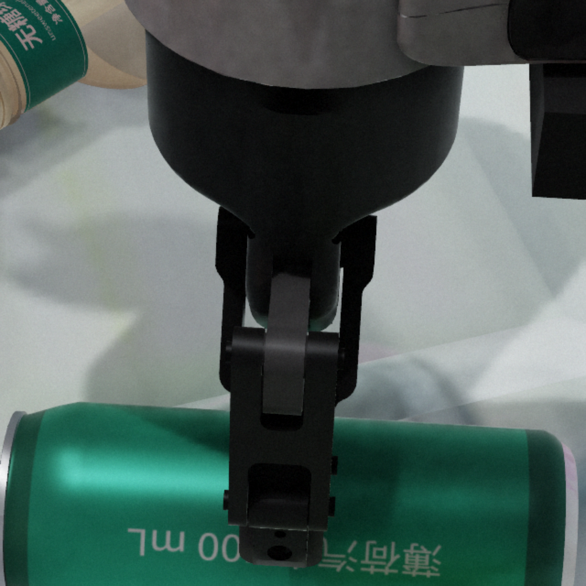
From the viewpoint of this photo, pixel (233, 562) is 60.3 centimeters away.
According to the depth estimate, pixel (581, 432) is 69.9 centimeters from the camera.
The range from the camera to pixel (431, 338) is 72.6 centimeters.
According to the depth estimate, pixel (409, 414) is 70.2 centimeters from the camera.
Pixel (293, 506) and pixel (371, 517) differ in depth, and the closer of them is pixel (293, 506).
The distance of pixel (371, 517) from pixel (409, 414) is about 10.5 centimeters.
